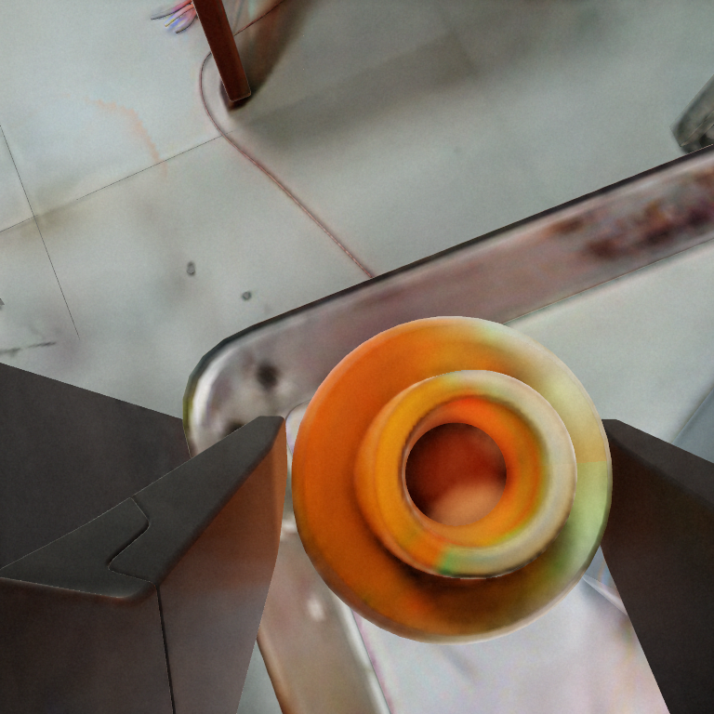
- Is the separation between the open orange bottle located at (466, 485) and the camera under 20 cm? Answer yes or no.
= yes
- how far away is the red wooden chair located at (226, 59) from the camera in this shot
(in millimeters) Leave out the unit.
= 834
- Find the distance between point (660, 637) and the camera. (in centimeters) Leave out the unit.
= 8.5
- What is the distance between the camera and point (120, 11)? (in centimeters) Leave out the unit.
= 94.6
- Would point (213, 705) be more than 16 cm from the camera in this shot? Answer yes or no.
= no
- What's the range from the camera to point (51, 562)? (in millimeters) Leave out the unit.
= 62
